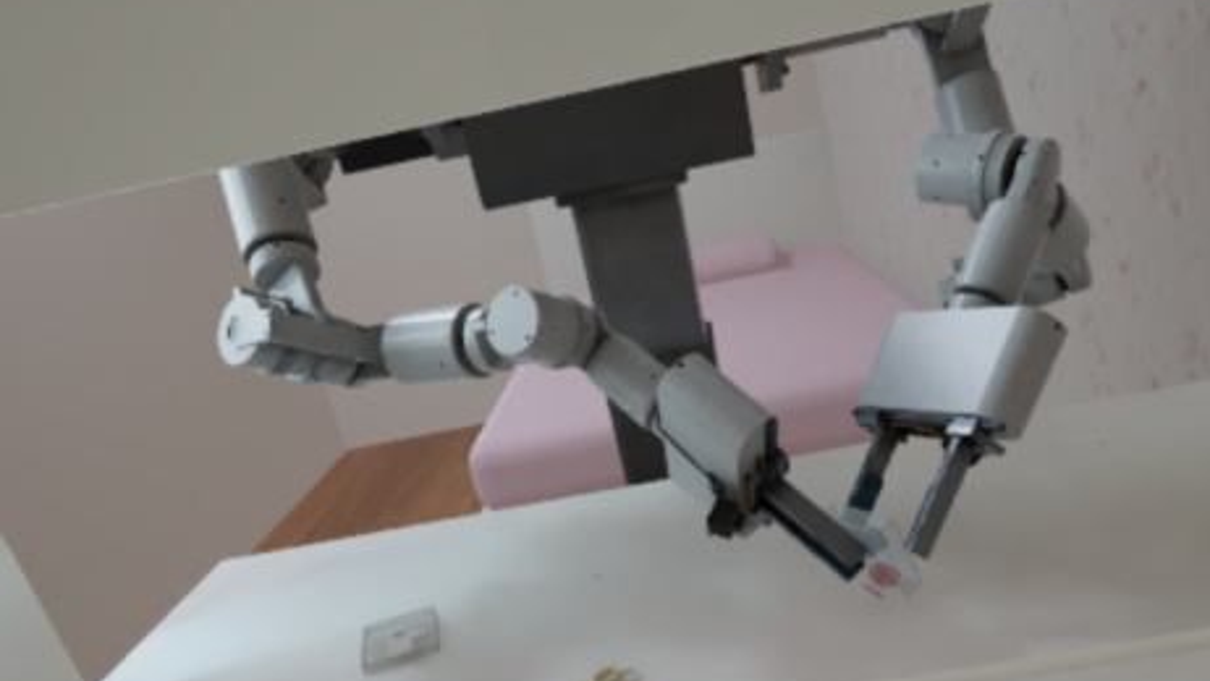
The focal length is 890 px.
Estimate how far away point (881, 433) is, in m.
0.732
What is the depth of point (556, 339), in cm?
74.4
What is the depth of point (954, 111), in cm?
98.4
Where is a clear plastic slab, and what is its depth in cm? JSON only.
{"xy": [402, 637], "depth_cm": 78.4}
